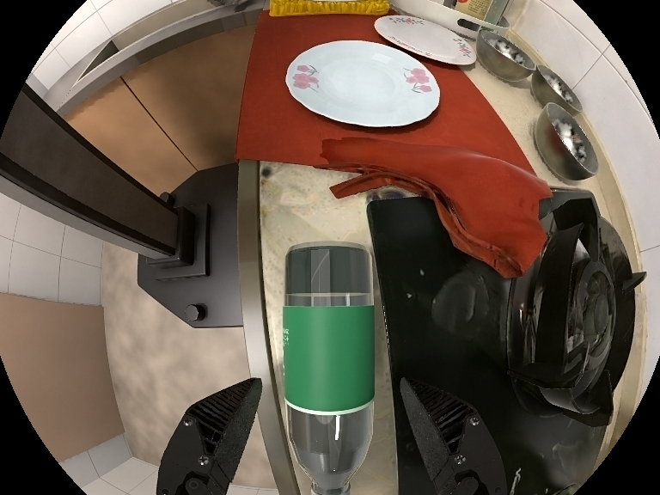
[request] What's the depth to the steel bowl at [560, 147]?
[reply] approx. 16.6 cm
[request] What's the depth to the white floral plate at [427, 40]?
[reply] approx. 26.2 cm
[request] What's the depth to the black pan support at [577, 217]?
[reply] approx. 13.1 cm
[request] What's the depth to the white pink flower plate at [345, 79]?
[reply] approx. 22.5 cm
